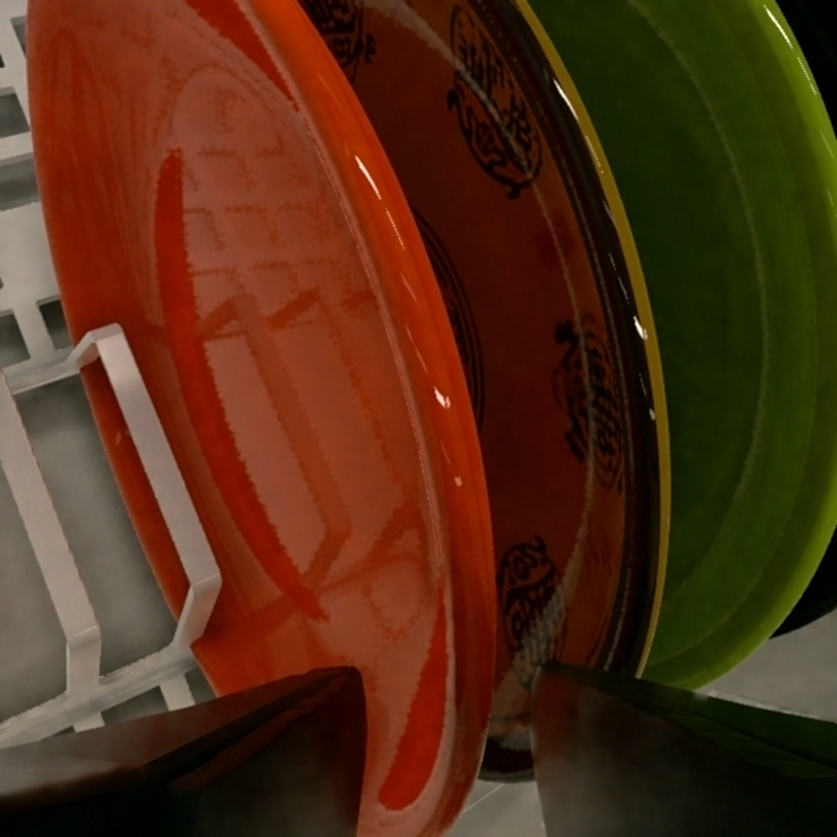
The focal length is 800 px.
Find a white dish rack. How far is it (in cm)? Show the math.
Position in the image: (34, 500)
Endpoints: (5, 475), (181, 475)
Size in the image = 181 − 5 = 176 px
True size ≈ 3.2 cm
Distance = focal length × true size ÷ size in the image = 800 × 3.2 ÷ 176 = 14.5 cm
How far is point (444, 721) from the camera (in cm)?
8.6
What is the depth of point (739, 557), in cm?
11.6
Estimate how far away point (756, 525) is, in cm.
11.3
